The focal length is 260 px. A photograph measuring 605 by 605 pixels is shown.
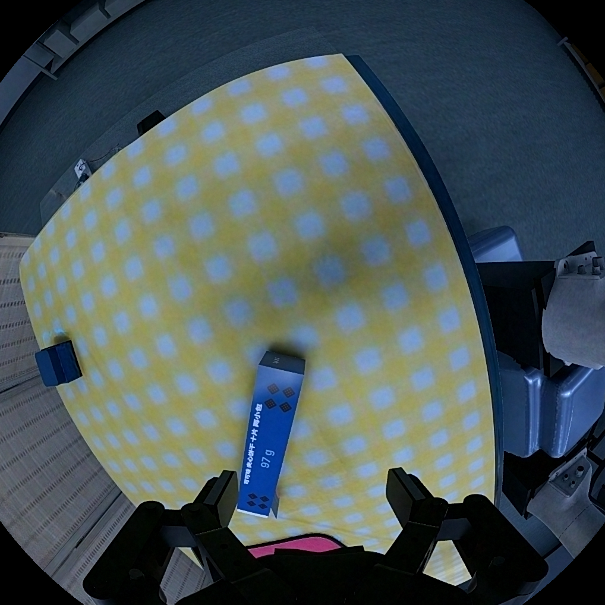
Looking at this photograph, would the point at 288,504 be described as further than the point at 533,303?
Yes

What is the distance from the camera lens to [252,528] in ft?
1.098

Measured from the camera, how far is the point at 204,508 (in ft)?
0.255

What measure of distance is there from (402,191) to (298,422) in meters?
0.309

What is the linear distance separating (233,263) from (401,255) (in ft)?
0.623

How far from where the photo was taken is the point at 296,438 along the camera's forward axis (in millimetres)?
305

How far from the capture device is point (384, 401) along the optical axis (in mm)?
294

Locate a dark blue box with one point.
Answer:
(53, 366)

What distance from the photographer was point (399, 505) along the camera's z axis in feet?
0.309

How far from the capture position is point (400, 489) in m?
0.098

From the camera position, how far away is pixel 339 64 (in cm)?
24.5

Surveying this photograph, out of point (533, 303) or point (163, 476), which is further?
point (163, 476)

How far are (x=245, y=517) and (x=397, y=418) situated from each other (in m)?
0.316

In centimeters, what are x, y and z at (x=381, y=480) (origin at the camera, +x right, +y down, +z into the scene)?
(11.9, 26.7, 31.0)

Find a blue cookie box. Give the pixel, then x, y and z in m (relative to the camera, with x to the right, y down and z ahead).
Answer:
(256, 497), at (-0.061, 0.257, 0.269)

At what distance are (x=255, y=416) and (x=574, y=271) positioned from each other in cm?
50.8

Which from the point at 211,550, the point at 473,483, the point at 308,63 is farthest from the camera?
the point at 473,483

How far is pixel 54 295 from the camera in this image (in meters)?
0.300

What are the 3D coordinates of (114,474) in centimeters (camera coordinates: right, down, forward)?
(-37.8, 34.7, 33.9)
